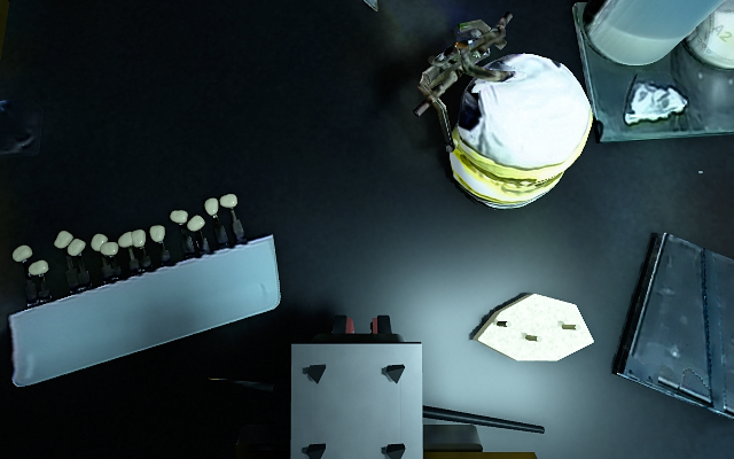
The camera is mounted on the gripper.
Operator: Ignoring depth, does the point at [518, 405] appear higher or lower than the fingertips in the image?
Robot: lower
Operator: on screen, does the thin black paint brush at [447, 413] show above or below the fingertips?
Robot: below
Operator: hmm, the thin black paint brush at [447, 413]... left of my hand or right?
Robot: right
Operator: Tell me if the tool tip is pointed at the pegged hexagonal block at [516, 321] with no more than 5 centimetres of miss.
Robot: no
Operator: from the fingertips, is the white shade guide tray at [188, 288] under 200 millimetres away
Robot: yes
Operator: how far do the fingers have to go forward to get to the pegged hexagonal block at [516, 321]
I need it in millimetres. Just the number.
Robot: 37
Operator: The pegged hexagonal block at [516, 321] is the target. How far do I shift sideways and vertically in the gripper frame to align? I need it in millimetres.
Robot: 85 to the right, 20 down
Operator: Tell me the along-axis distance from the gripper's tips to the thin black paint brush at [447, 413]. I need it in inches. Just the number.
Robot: 0.5
